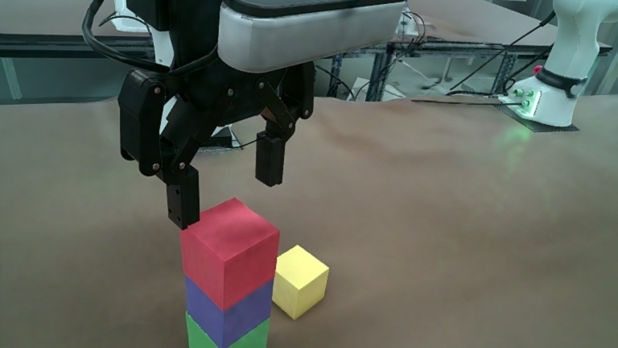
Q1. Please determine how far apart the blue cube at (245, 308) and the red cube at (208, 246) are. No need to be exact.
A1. 8 centimetres.

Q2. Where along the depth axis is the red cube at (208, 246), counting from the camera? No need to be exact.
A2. 33 centimetres.

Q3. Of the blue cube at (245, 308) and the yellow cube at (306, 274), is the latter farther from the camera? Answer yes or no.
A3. Yes.

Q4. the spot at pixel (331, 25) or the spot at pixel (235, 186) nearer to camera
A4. The spot at pixel (331, 25).

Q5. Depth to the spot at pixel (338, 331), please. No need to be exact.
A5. 56 centimetres.

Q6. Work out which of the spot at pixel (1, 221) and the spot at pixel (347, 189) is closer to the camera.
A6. The spot at pixel (1, 221).

